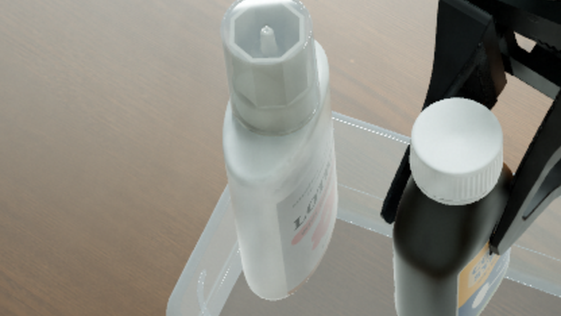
- Could you check if the spot at pixel (113, 242) is closer to the camera than 40 centimeters? Answer yes or no.
- No
- What depth does the camera see the white bottle @ (291, 192) at? A rough figure will do. Answer in a sentence.
- The white bottle @ (291, 192) has a depth from the camera of 66 centimeters.
- From this vantage point, how far off is the dark bottle @ (444, 234)? A rough figure will do. Use a full sentence.
- The distance between the camera and the dark bottle @ (444, 234) comes out to 64 centimeters.
- Compute the norm of the vector from the spot at pixel (414, 269) to the spot at pixel (96, 83). A rough figure will do. Answer in a sentence.
- The real-world distance between the spot at pixel (414, 269) and the spot at pixel (96, 83) is approximately 29 centimeters.
- Say the depth of the spot at pixel (126, 27). A rough figure will do. Use a full sentence.
- The distance between the camera and the spot at pixel (126, 27) comes out to 91 centimeters.
- Which is nearer to us in this shot, the spot at pixel (96, 83) or the spot at pixel (494, 157)? Answer in a sentence.
- Between the spot at pixel (96, 83) and the spot at pixel (494, 157), the one closer to the camera is the spot at pixel (494, 157).
- What is the true 3D distance from the white bottle @ (291, 192) to the dark bottle @ (444, 234)? A rough figure will do. Answer in a sentence.
- From the white bottle @ (291, 192) to the dark bottle @ (444, 234) it is 6 centimeters.
